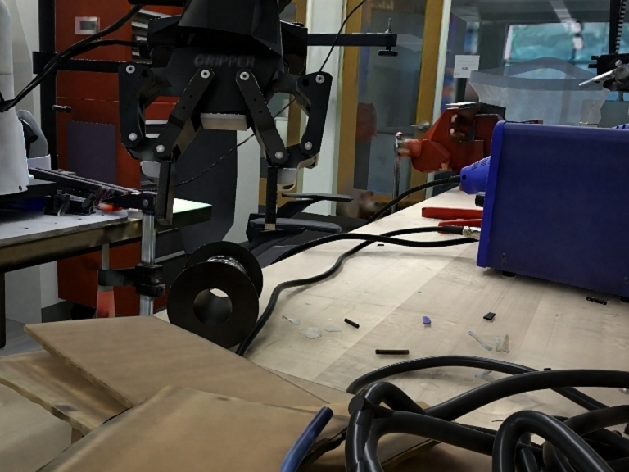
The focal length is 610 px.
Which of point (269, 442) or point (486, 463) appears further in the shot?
point (486, 463)

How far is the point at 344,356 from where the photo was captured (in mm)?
368

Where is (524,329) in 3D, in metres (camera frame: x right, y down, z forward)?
(0.148, 0.065, 0.435)

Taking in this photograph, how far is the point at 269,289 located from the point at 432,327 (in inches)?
5.30

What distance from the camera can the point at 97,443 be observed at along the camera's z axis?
14.2 cm

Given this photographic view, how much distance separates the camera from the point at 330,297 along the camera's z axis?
1.572 ft

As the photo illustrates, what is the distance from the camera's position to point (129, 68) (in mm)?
398

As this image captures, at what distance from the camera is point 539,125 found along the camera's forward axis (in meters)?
0.533

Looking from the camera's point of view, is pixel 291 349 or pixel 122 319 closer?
pixel 122 319

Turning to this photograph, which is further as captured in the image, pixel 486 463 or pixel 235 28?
pixel 235 28

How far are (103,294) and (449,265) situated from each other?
0.503 metres

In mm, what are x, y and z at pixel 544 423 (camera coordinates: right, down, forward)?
(62, 51, 168)

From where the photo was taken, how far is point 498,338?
39.1 centimetres

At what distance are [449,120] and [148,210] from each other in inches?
23.44

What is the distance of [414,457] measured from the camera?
20.7 centimetres

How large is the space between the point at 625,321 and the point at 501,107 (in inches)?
29.64

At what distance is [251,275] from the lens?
40.8 centimetres
